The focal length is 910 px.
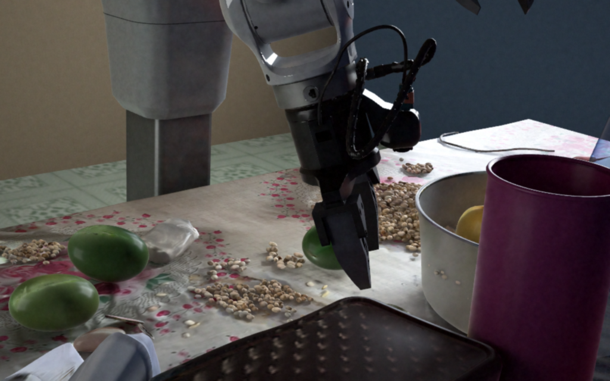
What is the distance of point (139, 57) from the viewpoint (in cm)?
125.5

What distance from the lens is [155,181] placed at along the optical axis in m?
1.34

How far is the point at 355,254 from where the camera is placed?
2.503 feet

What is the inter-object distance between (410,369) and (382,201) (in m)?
0.66

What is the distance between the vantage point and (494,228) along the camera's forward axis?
2.119 feet

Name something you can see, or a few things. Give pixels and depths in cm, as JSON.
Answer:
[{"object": "white wrapped packet", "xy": [162, 249], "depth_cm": 105.7}]

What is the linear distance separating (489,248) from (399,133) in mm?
162

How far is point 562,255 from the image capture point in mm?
620

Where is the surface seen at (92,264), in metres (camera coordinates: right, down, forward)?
(-0.227, 0.079, 0.966)

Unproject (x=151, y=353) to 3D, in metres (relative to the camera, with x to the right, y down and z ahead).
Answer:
(-0.109, 0.115, 0.638)

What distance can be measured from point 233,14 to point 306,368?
301 millimetres

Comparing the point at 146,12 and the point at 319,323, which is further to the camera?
the point at 146,12

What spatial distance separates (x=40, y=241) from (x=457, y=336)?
60.5 centimetres

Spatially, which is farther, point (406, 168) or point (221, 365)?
point (406, 168)

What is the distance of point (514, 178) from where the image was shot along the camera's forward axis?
2.289 feet

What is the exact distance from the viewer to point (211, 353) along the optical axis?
0.63 meters

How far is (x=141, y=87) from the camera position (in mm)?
1272

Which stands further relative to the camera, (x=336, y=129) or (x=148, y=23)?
(x=148, y=23)
